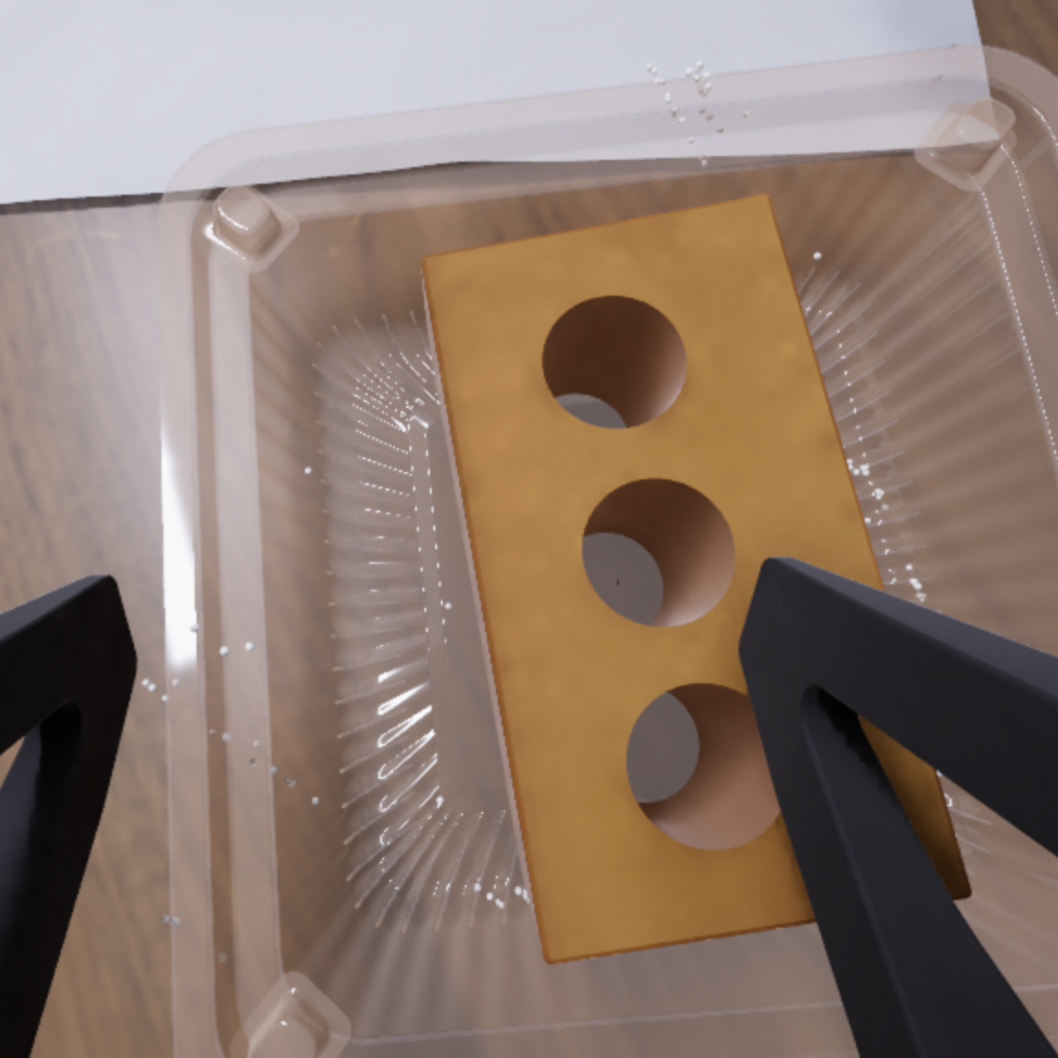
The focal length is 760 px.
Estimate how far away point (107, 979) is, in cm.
13.4
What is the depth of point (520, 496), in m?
0.10
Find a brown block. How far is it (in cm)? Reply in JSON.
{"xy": [531, 482], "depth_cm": 10.6}
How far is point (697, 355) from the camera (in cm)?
10.8
